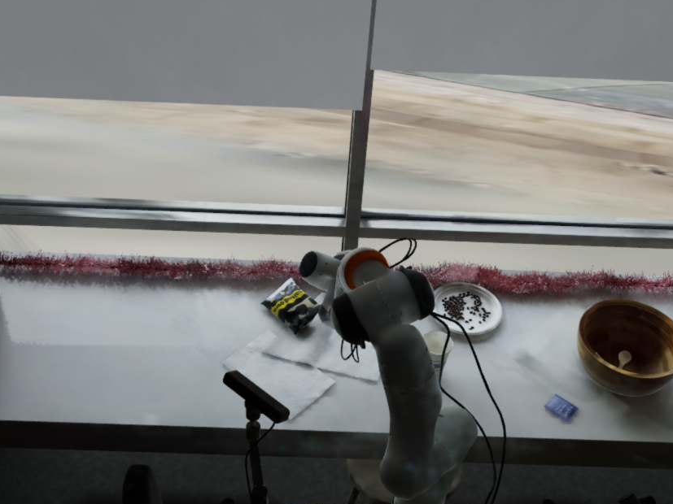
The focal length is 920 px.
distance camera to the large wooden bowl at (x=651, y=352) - 2.6 m
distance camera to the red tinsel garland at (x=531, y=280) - 2.9 m
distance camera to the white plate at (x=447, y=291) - 2.8 m
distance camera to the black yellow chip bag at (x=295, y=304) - 2.7 m
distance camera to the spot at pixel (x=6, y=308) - 2.7 m
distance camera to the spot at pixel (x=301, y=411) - 2.5 m
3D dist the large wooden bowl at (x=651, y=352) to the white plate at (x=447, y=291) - 0.6 m
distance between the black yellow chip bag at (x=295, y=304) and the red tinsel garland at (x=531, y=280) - 0.7 m
